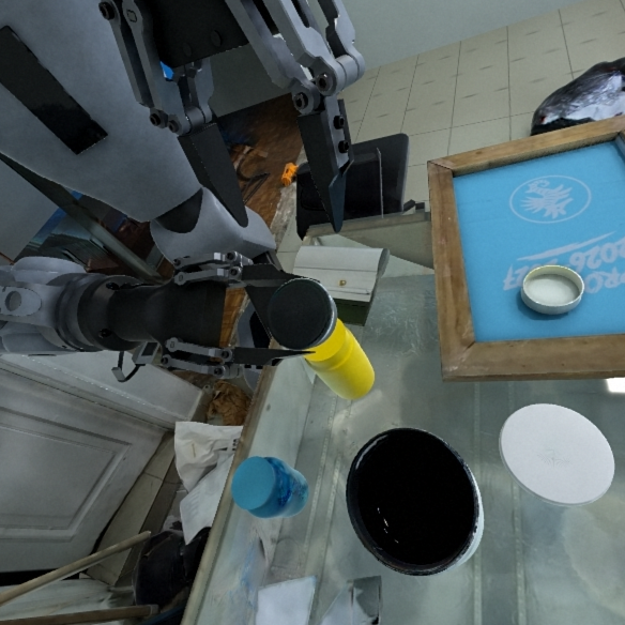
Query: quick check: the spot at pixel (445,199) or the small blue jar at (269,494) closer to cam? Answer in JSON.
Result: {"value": "small blue jar at (269,494)"}
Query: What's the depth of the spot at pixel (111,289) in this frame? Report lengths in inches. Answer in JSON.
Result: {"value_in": 11.6}
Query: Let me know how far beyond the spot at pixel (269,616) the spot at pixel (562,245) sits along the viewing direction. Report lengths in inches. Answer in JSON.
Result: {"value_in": 3.3}
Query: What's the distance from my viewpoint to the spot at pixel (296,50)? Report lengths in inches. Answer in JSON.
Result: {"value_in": 4.5}
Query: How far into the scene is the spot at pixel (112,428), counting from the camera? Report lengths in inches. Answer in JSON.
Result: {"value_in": 47.1}
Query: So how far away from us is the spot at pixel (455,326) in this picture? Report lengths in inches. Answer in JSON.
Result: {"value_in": 15.1}
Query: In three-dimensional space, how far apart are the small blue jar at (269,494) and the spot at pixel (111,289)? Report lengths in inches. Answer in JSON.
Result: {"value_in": 8.9}
